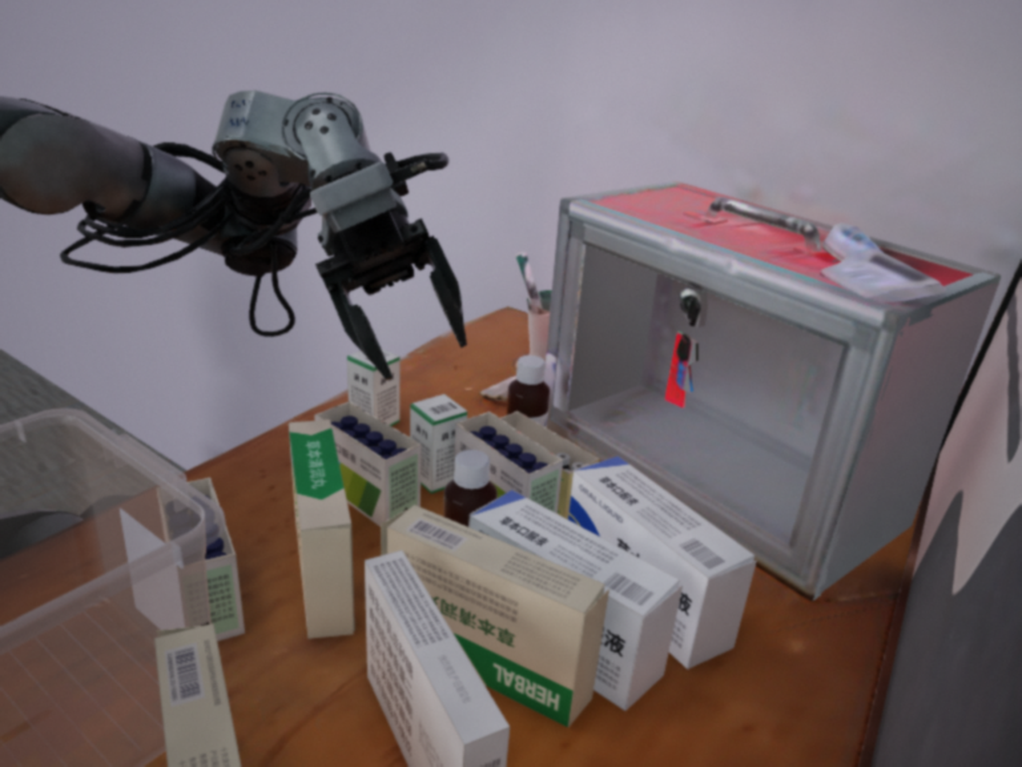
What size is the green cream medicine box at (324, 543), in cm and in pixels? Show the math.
True size ≈ 17.3 cm
Edges: (313, 420), (334, 636)
Size in pixels = √((334 - 313)² + (636 - 420)²) = 217 px
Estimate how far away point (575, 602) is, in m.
0.484
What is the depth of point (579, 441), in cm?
82.0
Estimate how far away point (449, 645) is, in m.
0.443
